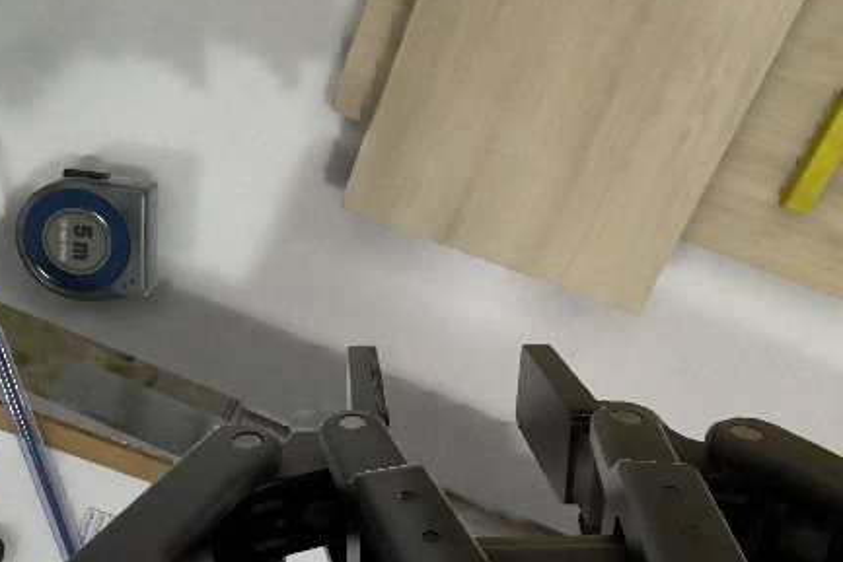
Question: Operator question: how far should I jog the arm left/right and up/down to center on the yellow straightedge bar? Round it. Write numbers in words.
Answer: Right twenty-two centimetres, up two centimetres.

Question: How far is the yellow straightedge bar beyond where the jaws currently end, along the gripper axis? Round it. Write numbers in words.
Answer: Twenty centimetres.

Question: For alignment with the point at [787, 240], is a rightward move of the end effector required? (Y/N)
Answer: Y.

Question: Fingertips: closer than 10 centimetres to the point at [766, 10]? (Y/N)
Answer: N.

